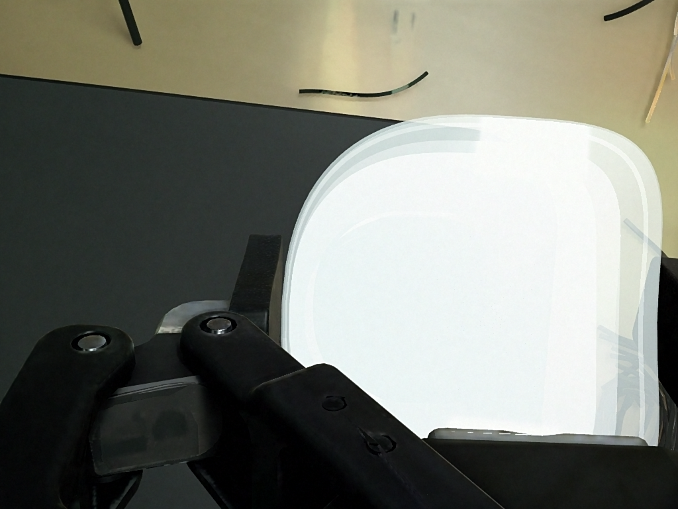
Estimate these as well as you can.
### Which one is farther, camera-wise: pixel [147, 99] or pixel [195, 386]? Format: JSON
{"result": "pixel [147, 99]"}

### how far apart pixel [292, 384] and pixel [167, 284]
Report lengths in centimeters. A rough figure will do. Format: JSON
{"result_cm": 29}

### Tell me how far into the scene pixel [191, 223] sits, measured from the camera. Report lengths in centimeters. A rough figure will do. Format: JSON
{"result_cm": 37}

### How much distance separates the camera from pixel [292, 384] (centimeters)? A rough figure will do. Format: JSON
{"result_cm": 9}

### With pixel [461, 437] as zero, what's the depth of pixel [4, 185] (centimeters)? A rough figure will do. Format: JSON
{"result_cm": 27}

### What's the z-distance of pixel [167, 284] from the camera (centimeters)? A rough figure will do. Format: JSON
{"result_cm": 37}

### Give the 3D distance separating pixel [195, 386] and pixel [461, 437]. Report lengths in centimeters. A rough figure will do. Format: JSON
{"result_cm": 4}

